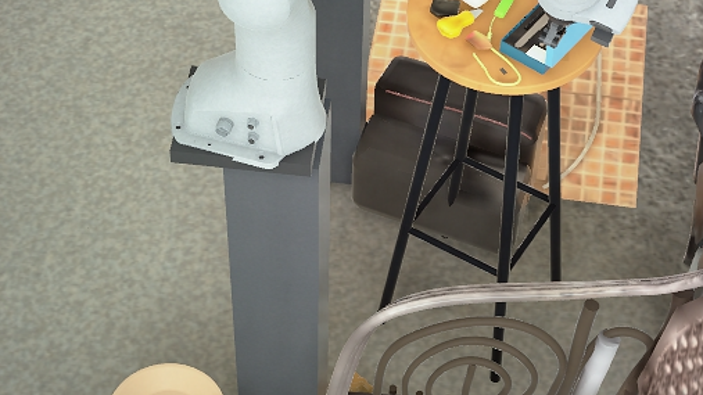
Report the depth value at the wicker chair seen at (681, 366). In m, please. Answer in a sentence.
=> From the look of it, the wicker chair seen at (681, 366) is 2.35 m from the camera.
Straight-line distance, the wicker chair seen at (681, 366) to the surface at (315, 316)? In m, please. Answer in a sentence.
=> The segment joining the wicker chair seen at (681, 366) and the surface at (315, 316) has a length of 0.60 m.
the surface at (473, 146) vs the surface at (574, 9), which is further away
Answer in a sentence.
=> In this photo, of the surface at (473, 146) and the surface at (574, 9), the more distant one is the surface at (473, 146).
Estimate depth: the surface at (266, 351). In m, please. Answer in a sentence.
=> The camera is separated from the surface at (266, 351) by 2.70 m.
